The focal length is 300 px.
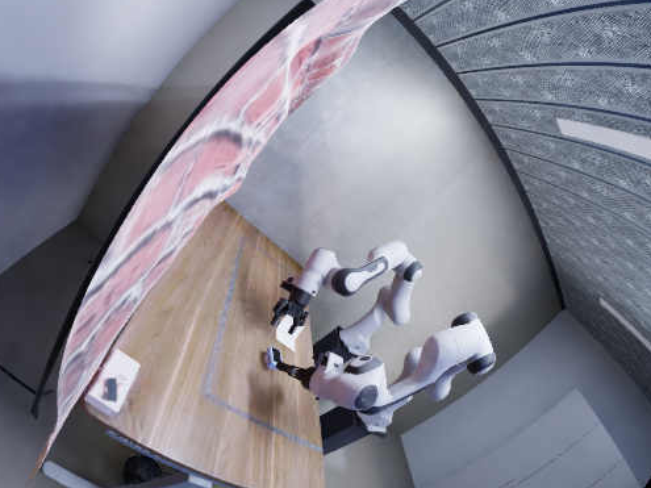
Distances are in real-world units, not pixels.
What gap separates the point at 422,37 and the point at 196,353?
1.928 meters

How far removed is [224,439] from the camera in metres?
0.612

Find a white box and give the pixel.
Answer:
(105,396)

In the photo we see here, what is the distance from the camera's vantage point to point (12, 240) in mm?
867

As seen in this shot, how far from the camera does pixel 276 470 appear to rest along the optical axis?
2.142 feet

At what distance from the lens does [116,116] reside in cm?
118.5

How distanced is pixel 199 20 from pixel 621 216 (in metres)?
2.334

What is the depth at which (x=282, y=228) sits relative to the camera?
1859mm

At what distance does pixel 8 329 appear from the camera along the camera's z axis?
2.580 ft

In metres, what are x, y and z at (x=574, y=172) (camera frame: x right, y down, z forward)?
(1.334, -0.355, 1.188)

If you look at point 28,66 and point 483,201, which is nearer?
point 28,66

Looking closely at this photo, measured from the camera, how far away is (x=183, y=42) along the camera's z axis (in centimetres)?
119.8

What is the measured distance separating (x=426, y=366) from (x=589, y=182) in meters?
1.287

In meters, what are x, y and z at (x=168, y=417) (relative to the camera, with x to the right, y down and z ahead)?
(-0.344, 0.403, 0.539)

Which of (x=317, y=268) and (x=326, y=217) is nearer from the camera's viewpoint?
(x=317, y=268)

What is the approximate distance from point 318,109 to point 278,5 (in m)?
0.678

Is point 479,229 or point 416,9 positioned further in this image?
point 479,229

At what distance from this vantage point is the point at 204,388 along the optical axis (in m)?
0.690
